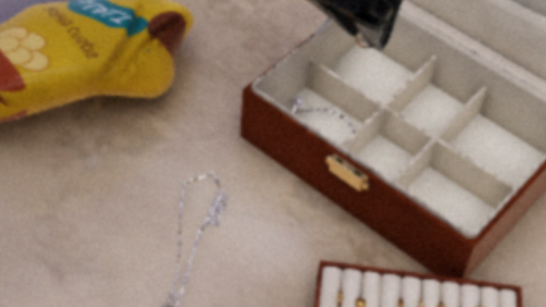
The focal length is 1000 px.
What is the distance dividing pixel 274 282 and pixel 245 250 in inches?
1.43

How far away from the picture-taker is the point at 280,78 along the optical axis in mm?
845

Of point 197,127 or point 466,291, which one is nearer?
point 466,291

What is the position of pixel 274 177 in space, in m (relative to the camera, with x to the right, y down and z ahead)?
(0.002, 0.020, 0.835)

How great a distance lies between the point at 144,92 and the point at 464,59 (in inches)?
10.86

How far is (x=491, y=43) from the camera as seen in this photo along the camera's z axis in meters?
0.86

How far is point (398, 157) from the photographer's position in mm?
850

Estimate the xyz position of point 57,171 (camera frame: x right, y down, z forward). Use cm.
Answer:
(-17.8, 1.5, 82.5)

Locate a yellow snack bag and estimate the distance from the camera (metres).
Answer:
[67,50], 0.794 metres

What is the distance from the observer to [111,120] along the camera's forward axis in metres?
0.86

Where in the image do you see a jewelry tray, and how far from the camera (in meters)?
(469, 293), 0.745 meters

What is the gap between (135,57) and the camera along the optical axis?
0.83 metres

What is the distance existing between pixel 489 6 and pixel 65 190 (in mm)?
385

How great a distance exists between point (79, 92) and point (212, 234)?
156mm

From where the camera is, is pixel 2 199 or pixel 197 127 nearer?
pixel 2 199

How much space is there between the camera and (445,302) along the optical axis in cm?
74.0

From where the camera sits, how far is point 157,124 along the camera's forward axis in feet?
2.84

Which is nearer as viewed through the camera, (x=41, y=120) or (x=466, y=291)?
(x=466, y=291)

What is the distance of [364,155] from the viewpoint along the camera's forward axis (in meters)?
0.85
